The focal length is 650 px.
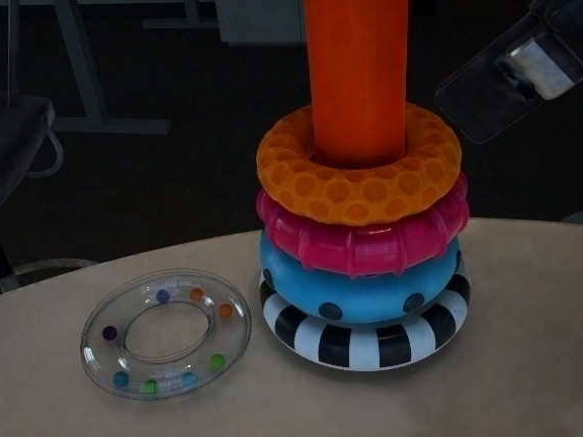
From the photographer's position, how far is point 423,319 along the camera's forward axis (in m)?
0.295

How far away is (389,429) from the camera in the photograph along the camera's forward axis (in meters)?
0.279

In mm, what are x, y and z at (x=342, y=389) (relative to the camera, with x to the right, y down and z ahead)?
(23, 79, 299)

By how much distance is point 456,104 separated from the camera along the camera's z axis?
195 millimetres

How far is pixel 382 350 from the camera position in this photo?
288mm

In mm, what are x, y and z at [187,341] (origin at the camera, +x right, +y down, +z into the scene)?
(-53, 63, 332)

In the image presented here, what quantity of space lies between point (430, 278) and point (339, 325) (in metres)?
0.046

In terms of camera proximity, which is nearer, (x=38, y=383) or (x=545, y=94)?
(x=545, y=94)

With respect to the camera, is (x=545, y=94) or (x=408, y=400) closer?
(x=545, y=94)

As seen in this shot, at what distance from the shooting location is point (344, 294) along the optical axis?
0.280 meters

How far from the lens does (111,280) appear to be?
14.82 inches

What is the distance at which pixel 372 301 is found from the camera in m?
0.279

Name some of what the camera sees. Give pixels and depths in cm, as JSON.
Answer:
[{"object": "orange ring", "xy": [347, 198], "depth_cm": 25.0}, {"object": "clear ring", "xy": [231, 308], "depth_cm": 31.8}]

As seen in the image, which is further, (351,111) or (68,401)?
(68,401)

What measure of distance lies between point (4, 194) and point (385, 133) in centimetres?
102.6

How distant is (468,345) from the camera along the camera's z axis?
1.030 feet

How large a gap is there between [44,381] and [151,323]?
0.193 feet

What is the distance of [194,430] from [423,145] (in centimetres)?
15.8
